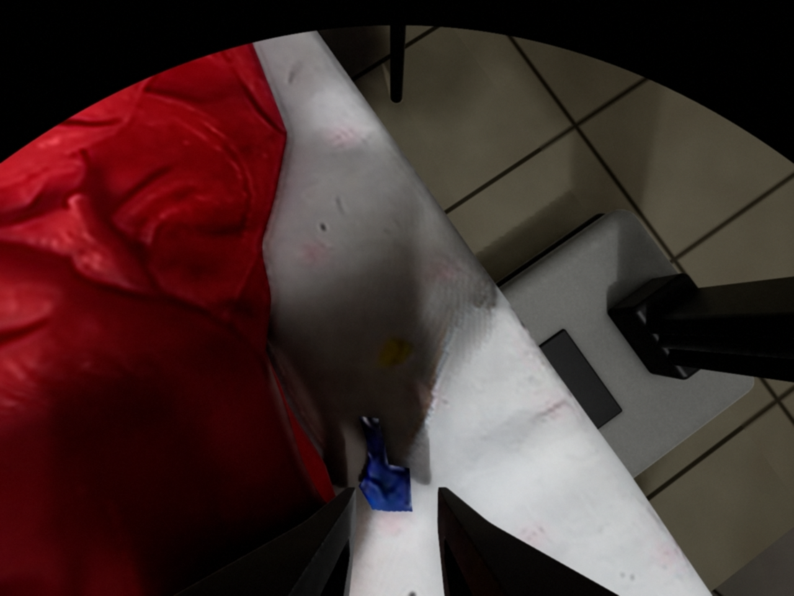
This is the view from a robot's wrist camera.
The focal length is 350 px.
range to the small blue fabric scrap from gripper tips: 0.01 metres
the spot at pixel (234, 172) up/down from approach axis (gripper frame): 0.11 metres up
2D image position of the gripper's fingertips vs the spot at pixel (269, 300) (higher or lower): lower
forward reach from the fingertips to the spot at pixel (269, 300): 0.02 metres
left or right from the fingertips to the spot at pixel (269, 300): left
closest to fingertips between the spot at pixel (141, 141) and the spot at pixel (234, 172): the spot at pixel (234, 172)
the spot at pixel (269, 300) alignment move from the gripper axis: 0.05 metres to the left; 0.06 metres up
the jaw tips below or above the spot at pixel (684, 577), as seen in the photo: above
